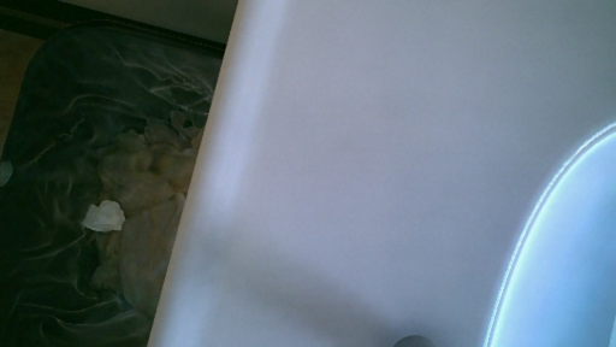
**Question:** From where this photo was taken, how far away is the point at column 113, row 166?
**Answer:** 81.0 centimetres

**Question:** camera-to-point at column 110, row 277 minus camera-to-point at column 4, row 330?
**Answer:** 20.5 centimetres

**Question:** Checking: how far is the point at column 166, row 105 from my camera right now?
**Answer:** 92.4 centimetres

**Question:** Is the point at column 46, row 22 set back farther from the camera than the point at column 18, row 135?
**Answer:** yes

